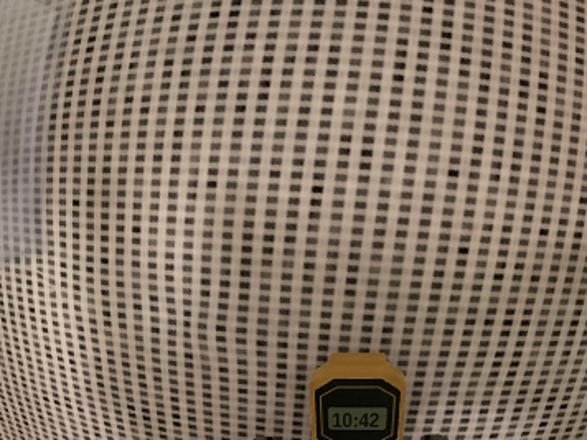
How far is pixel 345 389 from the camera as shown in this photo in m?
0.12

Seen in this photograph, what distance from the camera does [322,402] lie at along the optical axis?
0.400 feet

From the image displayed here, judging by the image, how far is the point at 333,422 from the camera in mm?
122

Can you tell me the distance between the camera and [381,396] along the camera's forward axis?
0.390 ft

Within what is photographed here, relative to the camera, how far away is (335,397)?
0.12 metres

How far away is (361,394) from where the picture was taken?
0.393 feet

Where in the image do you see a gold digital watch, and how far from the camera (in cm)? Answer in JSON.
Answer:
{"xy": [371, 393], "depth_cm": 11.9}
